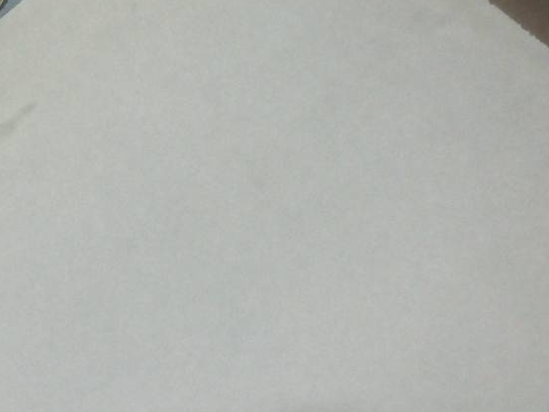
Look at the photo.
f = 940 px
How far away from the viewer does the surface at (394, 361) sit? 24.4 centimeters
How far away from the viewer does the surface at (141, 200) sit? 25.2 centimeters
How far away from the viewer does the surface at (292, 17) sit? 28.0 centimeters
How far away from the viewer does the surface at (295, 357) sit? 24.1 centimeters
